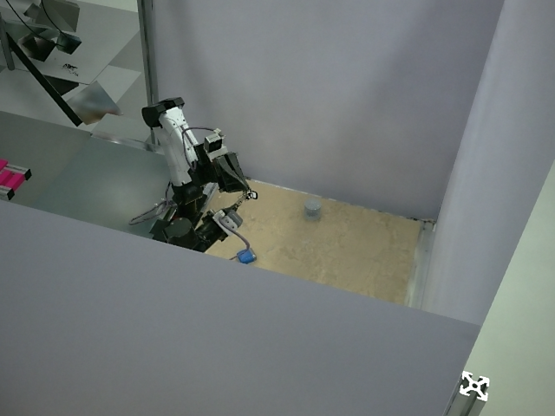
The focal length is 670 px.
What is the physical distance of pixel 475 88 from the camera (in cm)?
191.5

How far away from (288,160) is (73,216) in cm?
73.9

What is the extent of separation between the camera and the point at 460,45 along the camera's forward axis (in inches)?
72.69

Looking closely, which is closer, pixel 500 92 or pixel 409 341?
pixel 409 341

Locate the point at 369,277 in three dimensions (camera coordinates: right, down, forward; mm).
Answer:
(283, 214, 2056)

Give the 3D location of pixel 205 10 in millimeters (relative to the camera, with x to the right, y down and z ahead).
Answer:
(-218, -600, 2037)

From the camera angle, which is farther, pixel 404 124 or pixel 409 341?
pixel 404 124

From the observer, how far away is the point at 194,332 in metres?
0.98

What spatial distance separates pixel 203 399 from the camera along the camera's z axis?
1097mm

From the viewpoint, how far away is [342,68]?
2.01 meters

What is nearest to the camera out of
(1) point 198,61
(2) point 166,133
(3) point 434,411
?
(3) point 434,411

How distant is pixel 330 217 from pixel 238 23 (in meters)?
0.69

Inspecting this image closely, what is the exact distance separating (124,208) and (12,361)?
1035 millimetres

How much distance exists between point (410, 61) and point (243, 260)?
770 millimetres

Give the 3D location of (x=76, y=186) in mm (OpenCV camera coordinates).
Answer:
(-682, -72, 2275)

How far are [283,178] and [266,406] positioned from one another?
4.546 feet

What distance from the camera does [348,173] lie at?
7.439ft

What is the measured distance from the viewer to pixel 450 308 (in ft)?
3.84

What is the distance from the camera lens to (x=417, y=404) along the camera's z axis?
92.8 cm

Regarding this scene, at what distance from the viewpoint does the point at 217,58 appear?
213.5cm

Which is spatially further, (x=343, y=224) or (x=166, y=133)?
(x=343, y=224)

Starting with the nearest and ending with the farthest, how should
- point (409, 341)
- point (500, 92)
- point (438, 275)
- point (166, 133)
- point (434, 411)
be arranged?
1. point (409, 341)
2. point (434, 411)
3. point (500, 92)
4. point (438, 275)
5. point (166, 133)

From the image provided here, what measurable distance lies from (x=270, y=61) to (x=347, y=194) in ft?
1.80
